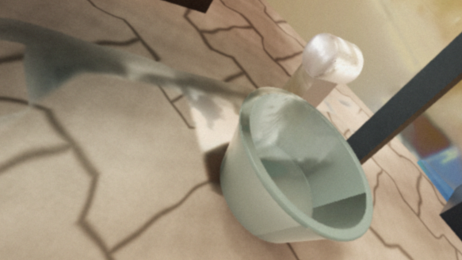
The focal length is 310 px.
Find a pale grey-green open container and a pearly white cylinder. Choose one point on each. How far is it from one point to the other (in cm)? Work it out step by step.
Pale grey-green open container: at (302, 172), depth ≈ 47.0 cm
Pearly white cylinder: at (340, 60), depth ≈ 46.8 cm
Difference across the image ≈ 17.7 cm
Depth difference = 47.0 - 46.8 = 0.2 cm
Total distance = √(difference across the image² + depth difference²) = √(17.7² + 0.2²) = 17.7 cm
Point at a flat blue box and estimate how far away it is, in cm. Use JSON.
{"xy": [444, 185], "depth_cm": 85.2}
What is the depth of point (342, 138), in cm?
45.8
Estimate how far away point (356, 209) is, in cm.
38.3
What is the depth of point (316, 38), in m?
0.494
